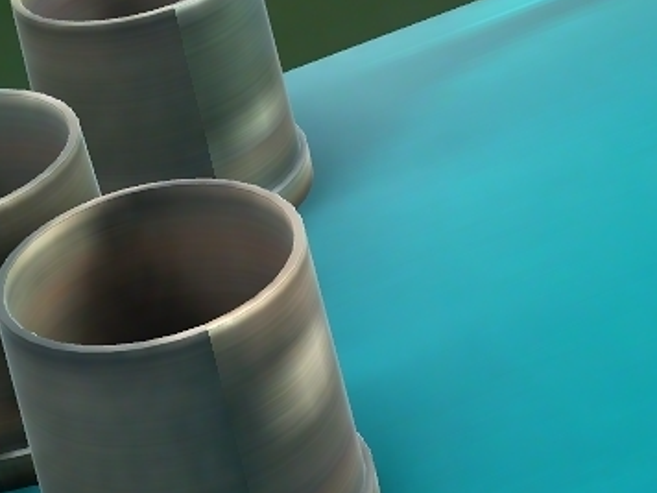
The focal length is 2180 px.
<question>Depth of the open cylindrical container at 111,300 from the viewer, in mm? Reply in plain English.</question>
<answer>The open cylindrical container at 111,300 lies at roughly 419 millimetres from the camera.</answer>
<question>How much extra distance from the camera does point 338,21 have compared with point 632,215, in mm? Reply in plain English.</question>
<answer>Depth-wise, point 338,21 exceeds point 632,215 by 1898 millimetres.</answer>
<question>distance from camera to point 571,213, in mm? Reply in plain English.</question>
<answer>The distance between the lens and point 571,213 is 495 millimetres.</answer>
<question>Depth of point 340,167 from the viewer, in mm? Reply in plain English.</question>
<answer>Point 340,167 appears at a camera distance of 532 millimetres.</answer>
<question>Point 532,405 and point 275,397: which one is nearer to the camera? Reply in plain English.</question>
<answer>Of point 532,405 and point 275,397, the camera is closer to point 275,397.</answer>
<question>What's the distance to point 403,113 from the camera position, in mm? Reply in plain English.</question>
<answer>The camera is separated from point 403,113 by 551 millimetres.</answer>
